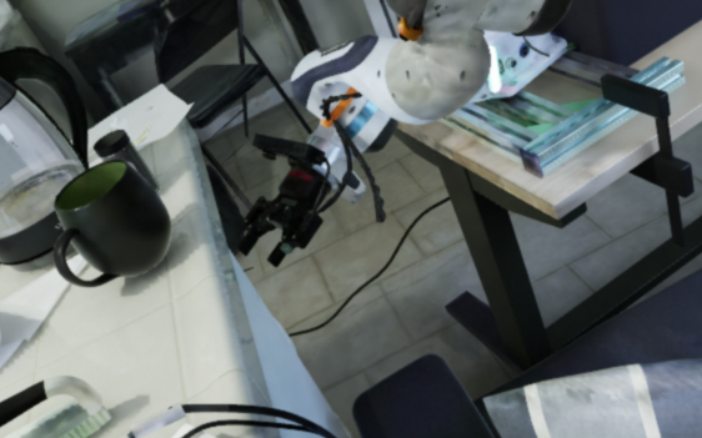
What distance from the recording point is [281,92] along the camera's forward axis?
2.904m

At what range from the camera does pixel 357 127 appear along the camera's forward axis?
110.2 centimetres

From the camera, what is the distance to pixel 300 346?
6.684ft

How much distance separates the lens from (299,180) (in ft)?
3.765

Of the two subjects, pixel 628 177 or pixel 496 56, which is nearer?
pixel 496 56

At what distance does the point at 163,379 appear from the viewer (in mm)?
640

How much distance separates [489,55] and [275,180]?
2.122m

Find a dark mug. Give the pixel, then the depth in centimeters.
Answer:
(131, 220), 74.7 centimeters

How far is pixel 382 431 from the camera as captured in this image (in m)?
0.914

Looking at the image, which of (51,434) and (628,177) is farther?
(628,177)

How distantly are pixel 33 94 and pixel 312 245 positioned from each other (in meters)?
1.162

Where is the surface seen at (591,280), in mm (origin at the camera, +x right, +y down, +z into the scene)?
(623, 159, 1814)

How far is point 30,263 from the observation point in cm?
89.1

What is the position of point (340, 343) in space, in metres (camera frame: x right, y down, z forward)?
(-0.030, 0.351, 1.982)

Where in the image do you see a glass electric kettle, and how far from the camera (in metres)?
[19, 146], 0.832 metres

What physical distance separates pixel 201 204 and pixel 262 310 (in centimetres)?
18.2

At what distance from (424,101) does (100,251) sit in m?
0.395

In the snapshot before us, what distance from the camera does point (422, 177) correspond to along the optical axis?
248.8 cm

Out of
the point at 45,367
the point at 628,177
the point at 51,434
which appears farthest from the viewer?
the point at 628,177
